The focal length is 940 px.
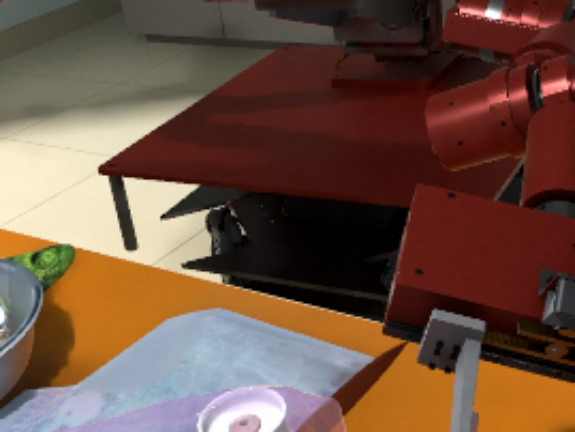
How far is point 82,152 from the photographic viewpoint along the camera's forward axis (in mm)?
2188

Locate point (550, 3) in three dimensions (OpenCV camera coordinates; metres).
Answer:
(0.228, -0.185, 0.837)

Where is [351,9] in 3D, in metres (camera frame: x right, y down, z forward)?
(0.081, -0.264, 1.218)

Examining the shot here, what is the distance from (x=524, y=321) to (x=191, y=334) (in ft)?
1.481

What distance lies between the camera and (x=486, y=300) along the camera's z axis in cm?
45.9

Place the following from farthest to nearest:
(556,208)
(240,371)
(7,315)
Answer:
(7,315) > (240,371) > (556,208)

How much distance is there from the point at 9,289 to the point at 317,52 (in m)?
0.919

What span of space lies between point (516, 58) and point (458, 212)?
255mm

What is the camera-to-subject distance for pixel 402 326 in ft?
1.572

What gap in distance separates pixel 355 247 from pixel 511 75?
70.7 cm

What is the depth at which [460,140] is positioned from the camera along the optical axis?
0.622 m

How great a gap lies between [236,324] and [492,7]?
1.195 feet

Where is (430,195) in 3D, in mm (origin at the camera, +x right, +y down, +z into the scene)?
(76, -11, 505)

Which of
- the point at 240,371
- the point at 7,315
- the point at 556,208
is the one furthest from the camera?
the point at 7,315

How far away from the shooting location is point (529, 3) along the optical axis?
83.6 centimetres

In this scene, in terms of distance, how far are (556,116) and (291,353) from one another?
1.100 feet

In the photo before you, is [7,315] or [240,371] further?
[7,315]

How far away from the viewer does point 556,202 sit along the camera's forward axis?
20.38 inches

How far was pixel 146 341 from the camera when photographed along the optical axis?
864 millimetres

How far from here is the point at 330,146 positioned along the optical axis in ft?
4.206

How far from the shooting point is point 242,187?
1.209 meters
